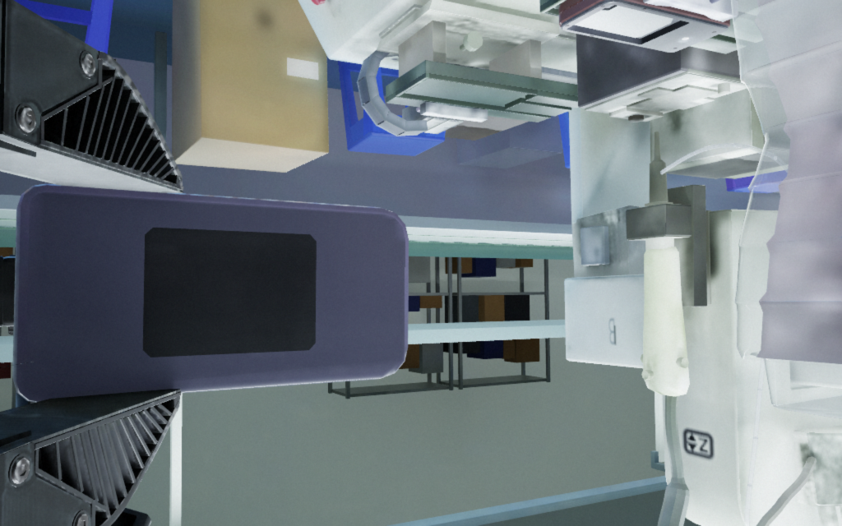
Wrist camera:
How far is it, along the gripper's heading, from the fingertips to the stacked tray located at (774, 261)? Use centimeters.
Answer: 4.3 cm ahead.
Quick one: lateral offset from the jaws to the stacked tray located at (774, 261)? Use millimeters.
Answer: 182 mm to the right.
